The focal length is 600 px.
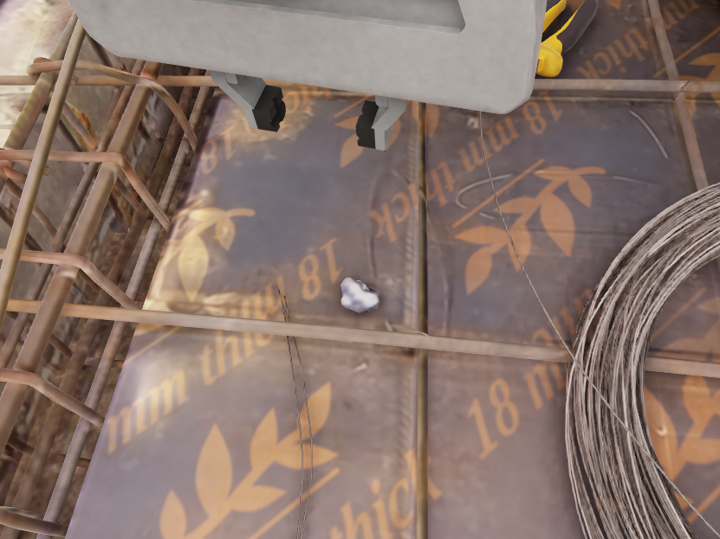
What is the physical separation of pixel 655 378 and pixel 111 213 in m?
0.686

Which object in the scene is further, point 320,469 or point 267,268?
point 267,268

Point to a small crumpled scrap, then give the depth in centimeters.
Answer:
(350, 300), 49.7 centimeters

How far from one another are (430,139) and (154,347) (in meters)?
0.323

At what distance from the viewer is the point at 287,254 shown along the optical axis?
54.0 cm

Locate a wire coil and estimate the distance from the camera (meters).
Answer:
(651, 496), 0.394 meters

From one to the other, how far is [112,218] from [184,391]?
43.2 cm

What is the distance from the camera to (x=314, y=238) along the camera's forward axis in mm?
546

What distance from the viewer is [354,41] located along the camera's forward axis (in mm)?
233

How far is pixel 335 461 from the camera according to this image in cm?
45.0

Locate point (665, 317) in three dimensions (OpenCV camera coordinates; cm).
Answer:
(24.7, 3.9, 48.5)

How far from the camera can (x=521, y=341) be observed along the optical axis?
0.485 metres

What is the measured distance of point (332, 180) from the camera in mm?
576

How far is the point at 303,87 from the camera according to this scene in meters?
0.640

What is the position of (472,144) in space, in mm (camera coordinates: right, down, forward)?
(111, -123, 584)

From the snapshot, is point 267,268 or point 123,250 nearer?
point 267,268

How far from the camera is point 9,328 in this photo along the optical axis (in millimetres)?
668

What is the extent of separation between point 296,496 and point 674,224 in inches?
13.88

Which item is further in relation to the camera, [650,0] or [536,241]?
[650,0]
